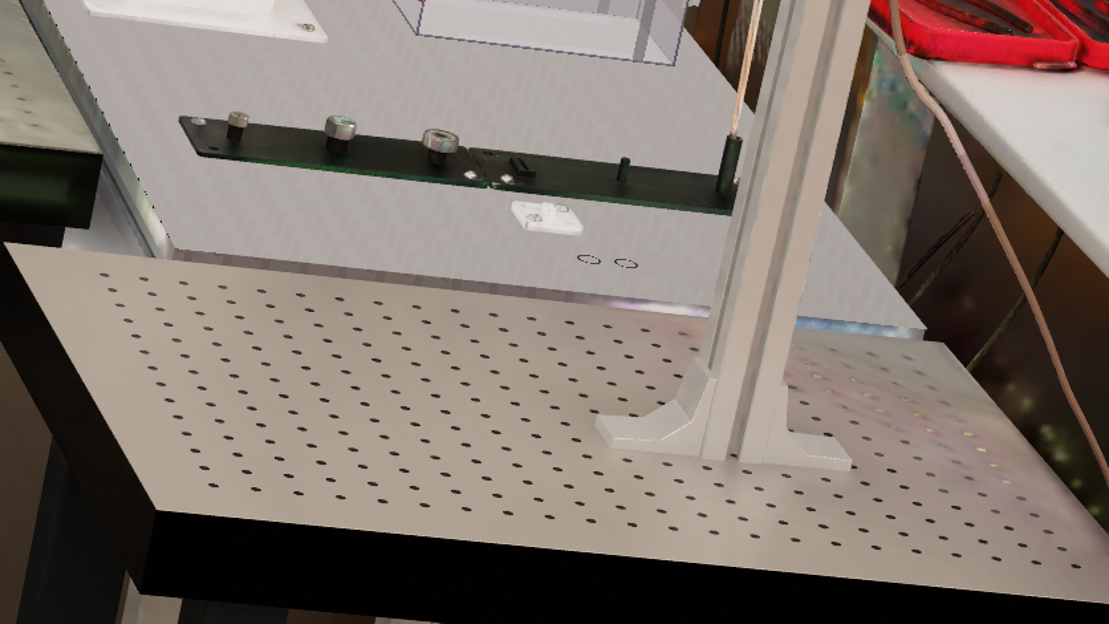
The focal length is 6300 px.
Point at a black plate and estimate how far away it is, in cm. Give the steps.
Location: (438, 167)
Edge pixels: (185, 135), (480, 168)
Size in pixels = √((480 − 185)² + (168 − 135)²) = 297 px
Actual size ≈ 20.0 cm
Depth = focal length × actual size ÷ size in pixels = 6300 × 20.0 ÷ 297 = 424.2 cm
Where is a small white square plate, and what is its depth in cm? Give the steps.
Location: (560, 221)
Edge pixels: (513, 213), (579, 220)
Size in pixels = √((579 − 513)² + (220 − 213)²) = 66 px
Actual size ≈ 4.3 cm
Depth = focal length × actual size ÷ size in pixels = 6300 × 4.3 ÷ 66 = 410.5 cm
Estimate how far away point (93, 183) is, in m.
4.017
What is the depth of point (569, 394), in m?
3.804
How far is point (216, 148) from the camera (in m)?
4.100
